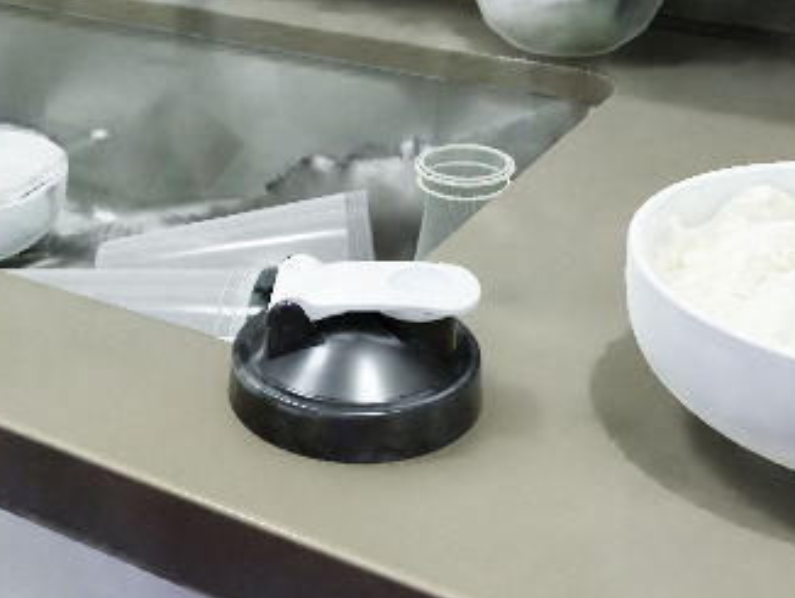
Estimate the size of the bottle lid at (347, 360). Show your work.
True size ≈ 9.3 cm
Opposite edges: (232, 353), (482, 369)
Apparent size = √((482 - 232)² + (369 - 353)²) = 251 px
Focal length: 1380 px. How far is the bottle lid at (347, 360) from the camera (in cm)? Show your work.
Depth = focal length · true size / apparent size = 1380 · 9.3 / 251 = 51.1 cm
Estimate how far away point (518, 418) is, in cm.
51.1
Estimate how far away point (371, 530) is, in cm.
45.4
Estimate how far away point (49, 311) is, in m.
0.60
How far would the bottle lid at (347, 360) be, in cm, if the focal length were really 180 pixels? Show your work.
Depth = focal length · true size / apparent size = 180 · 9.3 / 251 = 6.7 cm
